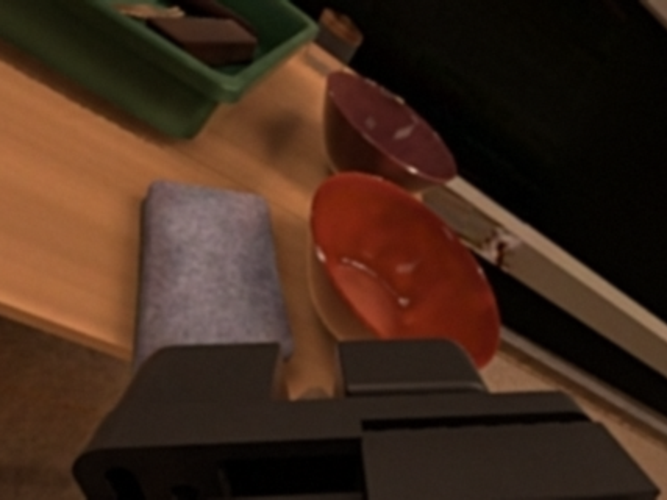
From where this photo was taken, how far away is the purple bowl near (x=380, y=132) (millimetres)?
roughly 382 millimetres

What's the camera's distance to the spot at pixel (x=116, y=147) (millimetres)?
roughly 208 millimetres

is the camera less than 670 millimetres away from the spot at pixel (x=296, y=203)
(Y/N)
Y

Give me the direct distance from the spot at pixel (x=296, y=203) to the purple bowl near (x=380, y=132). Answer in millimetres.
roughly 173 millimetres

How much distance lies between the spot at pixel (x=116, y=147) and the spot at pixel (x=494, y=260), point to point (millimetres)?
roughly 864 millimetres

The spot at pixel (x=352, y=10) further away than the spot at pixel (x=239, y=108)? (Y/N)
Y

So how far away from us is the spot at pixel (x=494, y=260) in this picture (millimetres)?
roughly 856 millimetres

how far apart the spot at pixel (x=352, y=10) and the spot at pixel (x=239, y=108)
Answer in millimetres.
roughly 493 millimetres

